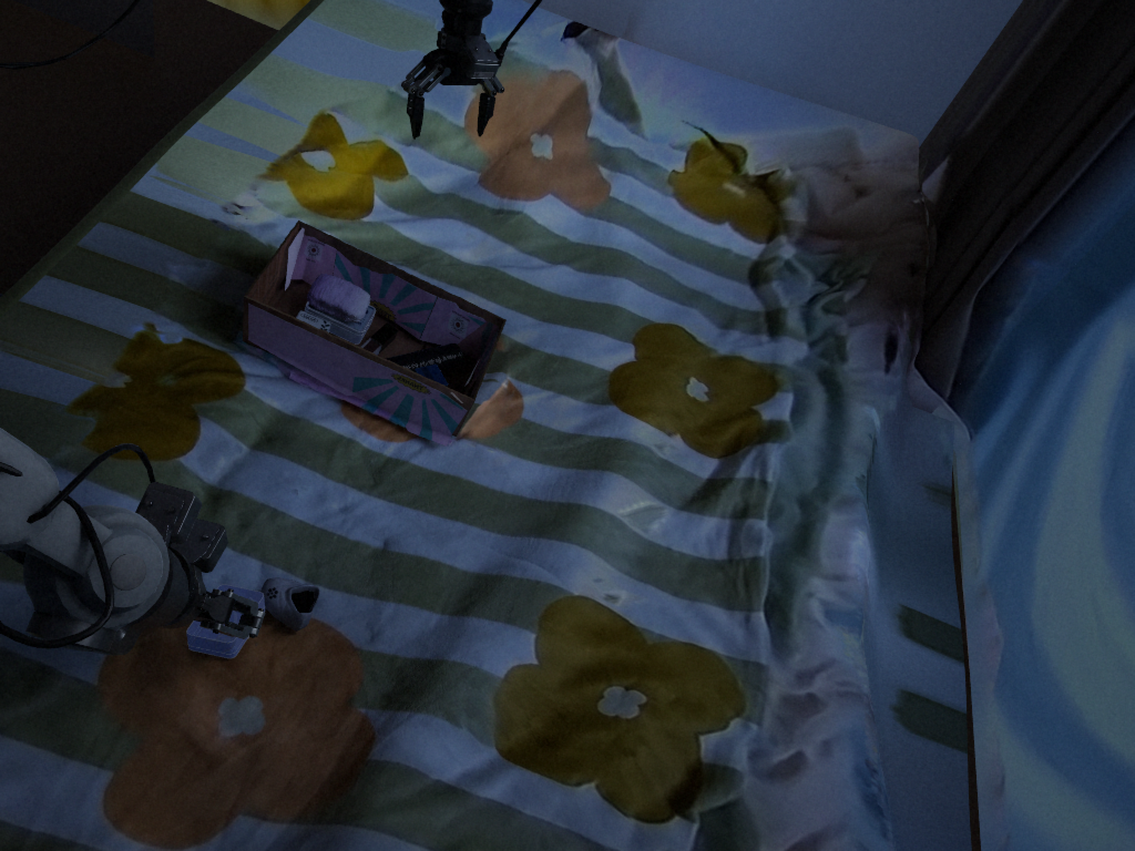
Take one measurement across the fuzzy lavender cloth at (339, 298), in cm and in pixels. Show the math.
Physical size ≈ 8.0 cm
Endpoints: (311, 286), (366, 309)
Apparent size = sqrt((366 - 311)^2 + (309 - 286)^2) = 60 px
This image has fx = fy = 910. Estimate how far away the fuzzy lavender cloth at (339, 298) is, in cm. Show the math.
Depth = focal length * physical size / apparent size = 910 * 8.0 / 60 = 121.3 cm
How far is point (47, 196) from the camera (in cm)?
201.4
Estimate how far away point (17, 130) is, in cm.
210.9
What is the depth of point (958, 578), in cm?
214.6
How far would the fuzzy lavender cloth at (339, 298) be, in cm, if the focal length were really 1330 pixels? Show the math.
Depth = focal length * physical size / apparent size = 1330 * 8.0 / 60 = 177.3 cm
